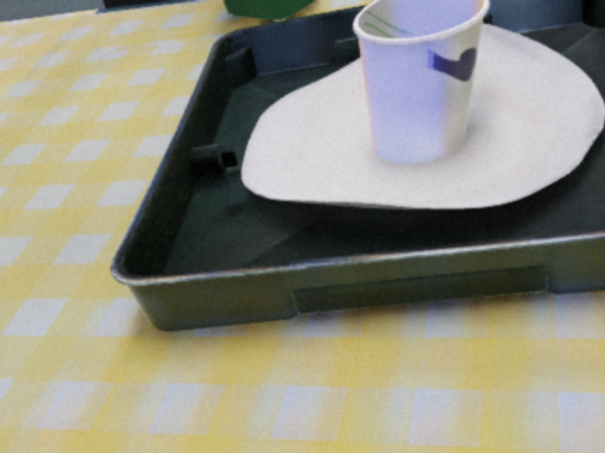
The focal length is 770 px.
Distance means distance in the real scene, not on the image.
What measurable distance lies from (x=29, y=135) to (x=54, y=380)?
0.28 meters

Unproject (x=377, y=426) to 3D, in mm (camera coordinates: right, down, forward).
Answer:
(29, 77, 296)

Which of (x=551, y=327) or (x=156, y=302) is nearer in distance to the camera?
(x=551, y=327)

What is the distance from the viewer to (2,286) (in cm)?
43.2

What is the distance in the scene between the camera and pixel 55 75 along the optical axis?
26.44 inches

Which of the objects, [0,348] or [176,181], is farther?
[176,181]

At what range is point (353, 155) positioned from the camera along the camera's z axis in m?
0.45

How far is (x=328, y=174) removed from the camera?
0.44m

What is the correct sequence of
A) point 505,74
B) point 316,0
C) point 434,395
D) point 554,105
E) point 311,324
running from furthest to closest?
point 316,0 > point 505,74 > point 554,105 > point 311,324 > point 434,395

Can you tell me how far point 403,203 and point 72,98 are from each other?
1.121ft

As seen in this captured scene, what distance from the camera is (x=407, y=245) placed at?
376mm

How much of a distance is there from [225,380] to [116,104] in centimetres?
32.7

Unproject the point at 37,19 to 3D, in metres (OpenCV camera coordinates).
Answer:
(-0.275, -0.216, 0.807)

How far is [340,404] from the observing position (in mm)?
309

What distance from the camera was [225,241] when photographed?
413mm

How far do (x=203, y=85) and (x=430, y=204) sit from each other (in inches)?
7.52

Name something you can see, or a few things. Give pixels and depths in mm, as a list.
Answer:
- paper cup [441, 48]: 381 mm

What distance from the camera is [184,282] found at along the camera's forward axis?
1.123 feet
